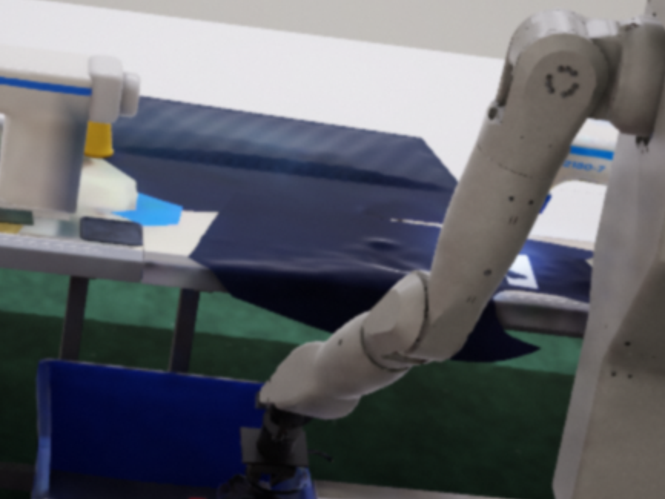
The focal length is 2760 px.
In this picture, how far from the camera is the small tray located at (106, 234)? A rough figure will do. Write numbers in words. Four hundred thirty-eight centimetres
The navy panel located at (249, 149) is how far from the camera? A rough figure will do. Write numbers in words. Four hundred eighty centimetres
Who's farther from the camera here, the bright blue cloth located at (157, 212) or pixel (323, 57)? Pixel (323, 57)
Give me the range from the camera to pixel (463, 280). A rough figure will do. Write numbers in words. Three hundred sixty-three centimetres
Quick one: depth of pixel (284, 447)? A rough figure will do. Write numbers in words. Four hundred seventeen centimetres
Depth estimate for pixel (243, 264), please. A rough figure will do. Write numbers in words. Four hundred thirty-four centimetres
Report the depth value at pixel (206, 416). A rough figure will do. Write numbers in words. Four hundred fifty-nine centimetres
